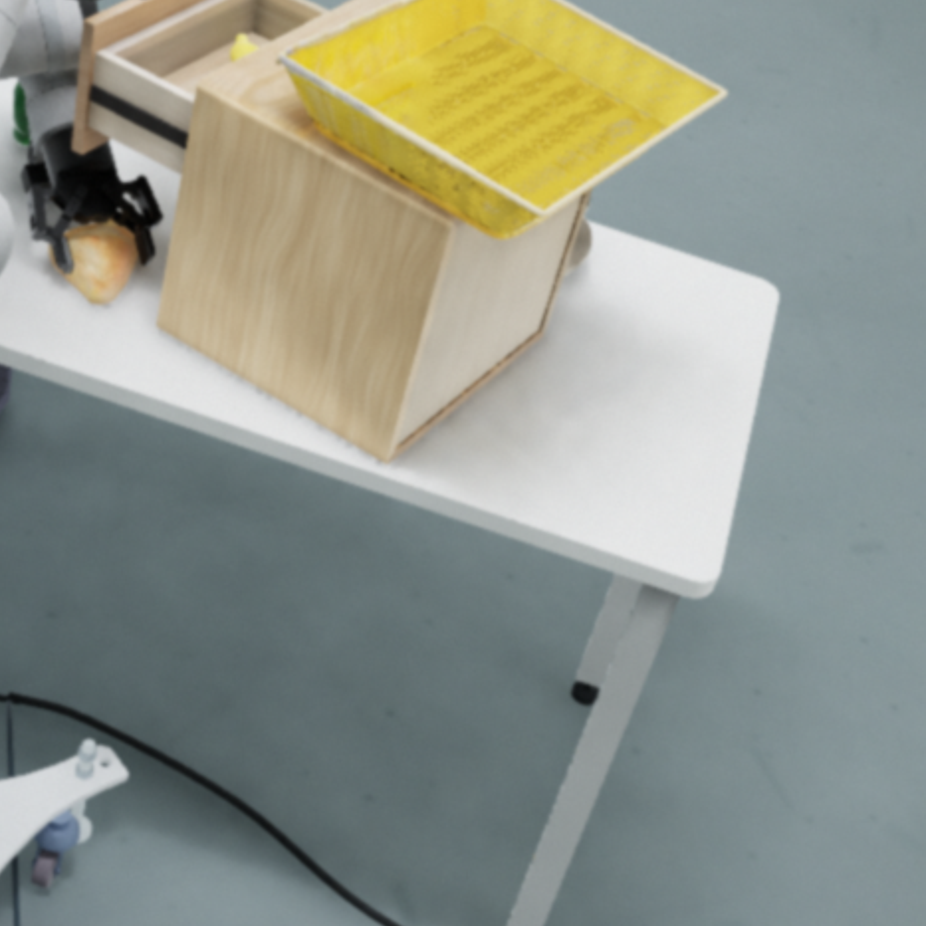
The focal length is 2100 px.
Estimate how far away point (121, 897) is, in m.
2.65
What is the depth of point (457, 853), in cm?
283.1
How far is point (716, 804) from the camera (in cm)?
300.9
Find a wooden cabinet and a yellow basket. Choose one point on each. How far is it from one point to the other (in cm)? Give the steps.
Wooden cabinet: at (272, 223), depth ≈ 215.7 cm
Yellow basket: at (375, 94), depth ≈ 215.3 cm
Offset in the image plane ≈ 16.9 cm
Depth offset = 215.7 − 215.3 = 0.4 cm
Total distance = √(offset in the image plane² + depth offset²) = √(16.9² + 0.4²) = 16.9 cm
